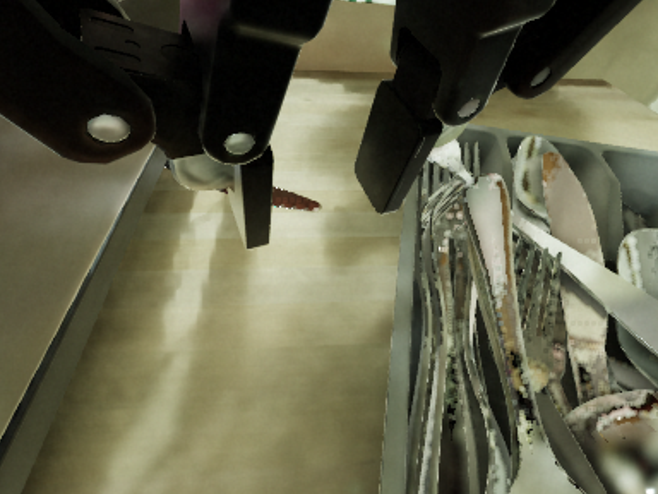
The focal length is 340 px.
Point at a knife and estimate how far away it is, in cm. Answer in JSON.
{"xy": [585, 343], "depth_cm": 14.3}
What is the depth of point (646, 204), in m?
0.244
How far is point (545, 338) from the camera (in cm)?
15.3
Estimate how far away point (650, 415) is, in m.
0.112
